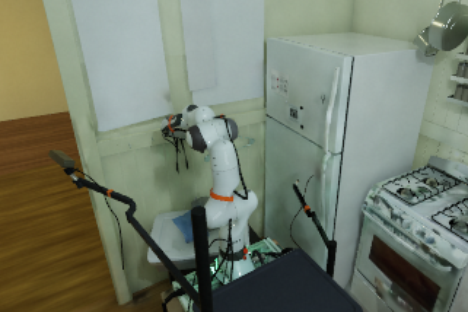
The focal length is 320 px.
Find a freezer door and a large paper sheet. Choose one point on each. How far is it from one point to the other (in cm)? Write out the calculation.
Freezer door: pixel (315, 80), depth ≈ 174.4 cm
Large paper sheet: pixel (112, 35), depth ≈ 161.8 cm
Gap across the image ≈ 105.0 cm
Depth gap = 174.4 − 161.8 = 12.6 cm
Straight-line distance = √(gap across the image² + depth gap²) = √(105.0² + 12.6²) = 105.8 cm
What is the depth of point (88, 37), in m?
1.56
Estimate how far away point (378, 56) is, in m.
1.66
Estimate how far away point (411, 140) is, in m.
2.14
